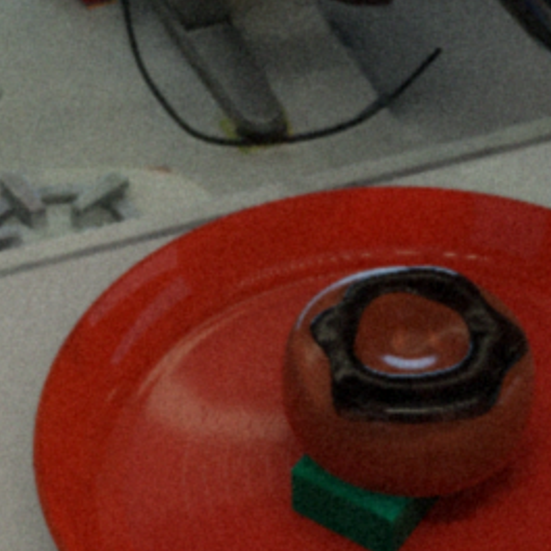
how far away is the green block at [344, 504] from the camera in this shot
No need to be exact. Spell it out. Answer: thirty-five centimetres
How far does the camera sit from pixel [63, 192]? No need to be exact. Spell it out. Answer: one hundred nine centimetres
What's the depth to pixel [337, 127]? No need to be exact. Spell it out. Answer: one hundred ninety-four centimetres
